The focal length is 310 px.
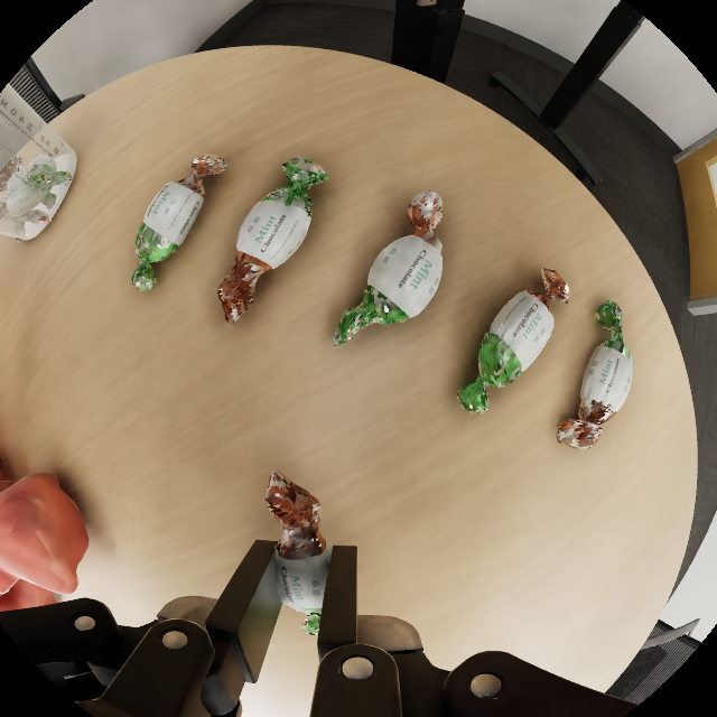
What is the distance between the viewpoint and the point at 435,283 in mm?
89

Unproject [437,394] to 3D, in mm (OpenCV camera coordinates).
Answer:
(26, 12, 100)

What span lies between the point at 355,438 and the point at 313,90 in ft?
0.498

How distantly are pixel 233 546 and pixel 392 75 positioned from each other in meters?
0.220

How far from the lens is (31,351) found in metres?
0.100

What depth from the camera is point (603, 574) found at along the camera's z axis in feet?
0.319

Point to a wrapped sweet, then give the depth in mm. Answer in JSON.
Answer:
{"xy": [303, 587], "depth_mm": 62}

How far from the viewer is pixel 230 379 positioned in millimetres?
100

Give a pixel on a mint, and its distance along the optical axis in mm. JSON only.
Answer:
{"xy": [390, 273], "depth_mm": 88}

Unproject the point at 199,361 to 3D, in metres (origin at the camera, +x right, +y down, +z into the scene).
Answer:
(-0.057, 0.001, 0.100)

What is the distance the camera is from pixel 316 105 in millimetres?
103

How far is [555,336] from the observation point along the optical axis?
0.328ft

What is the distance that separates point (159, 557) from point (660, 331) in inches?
10.32

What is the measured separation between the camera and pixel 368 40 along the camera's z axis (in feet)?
2.733

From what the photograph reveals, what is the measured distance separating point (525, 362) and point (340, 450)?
0.068 metres

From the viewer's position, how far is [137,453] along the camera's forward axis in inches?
3.91
